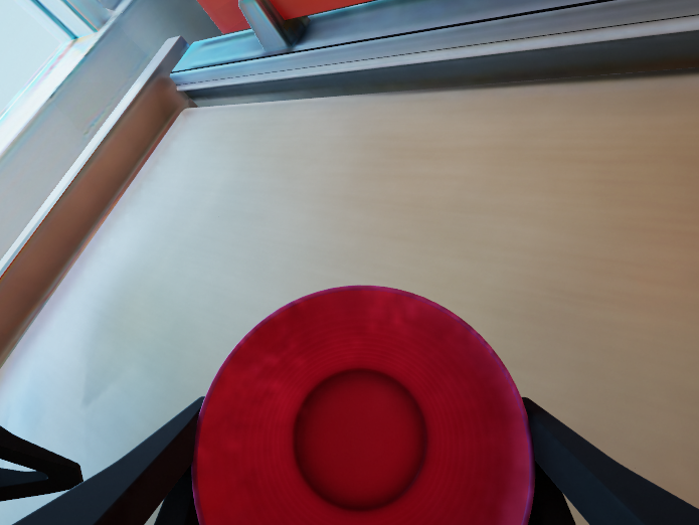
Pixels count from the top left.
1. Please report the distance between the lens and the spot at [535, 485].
108 millimetres
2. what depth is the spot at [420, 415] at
183 millimetres
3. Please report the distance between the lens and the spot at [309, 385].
179 millimetres
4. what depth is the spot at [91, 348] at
564 millimetres
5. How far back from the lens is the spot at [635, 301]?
294 millimetres
